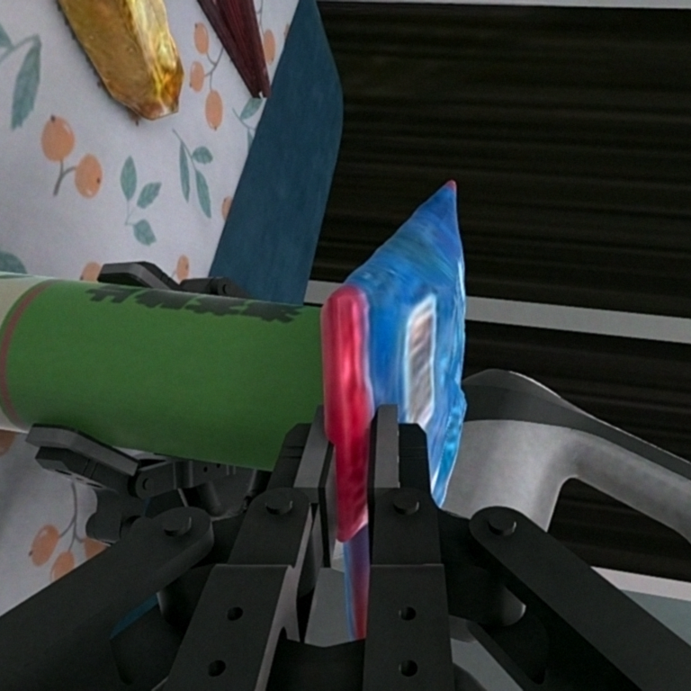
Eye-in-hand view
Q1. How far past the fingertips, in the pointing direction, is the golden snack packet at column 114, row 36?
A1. Around 0.236m.

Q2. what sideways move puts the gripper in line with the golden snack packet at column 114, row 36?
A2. Left 0.144m.

